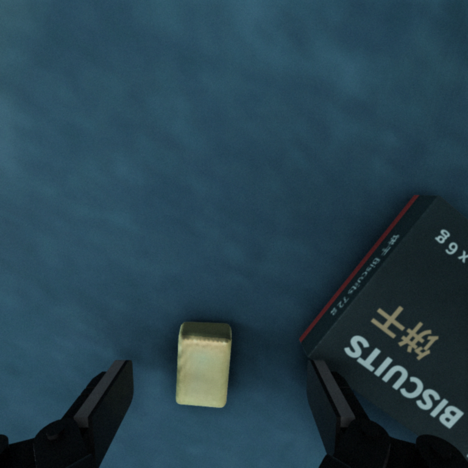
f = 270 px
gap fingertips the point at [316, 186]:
4 inches
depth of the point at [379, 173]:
5 inches
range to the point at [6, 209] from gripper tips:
5 inches
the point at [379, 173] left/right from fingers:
right: 3 inches
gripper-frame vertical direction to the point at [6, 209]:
up
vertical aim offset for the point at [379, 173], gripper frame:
up: 4 inches
